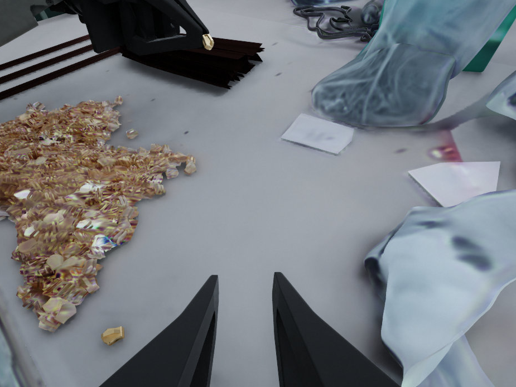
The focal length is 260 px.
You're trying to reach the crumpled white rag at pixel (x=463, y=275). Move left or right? Right, judging by the image.
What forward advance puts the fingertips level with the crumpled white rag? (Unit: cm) About 1.7 cm, forward only.
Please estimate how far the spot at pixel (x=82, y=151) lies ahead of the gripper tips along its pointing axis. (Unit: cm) 18.0 cm forward.
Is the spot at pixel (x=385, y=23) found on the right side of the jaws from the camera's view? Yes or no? yes
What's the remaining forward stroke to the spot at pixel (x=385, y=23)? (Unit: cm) Approx. 23.9 cm.
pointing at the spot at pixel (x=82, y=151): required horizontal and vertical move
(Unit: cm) Move 16.9 cm left and 0.6 cm up.
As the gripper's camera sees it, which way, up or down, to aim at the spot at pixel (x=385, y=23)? Nudge it up.
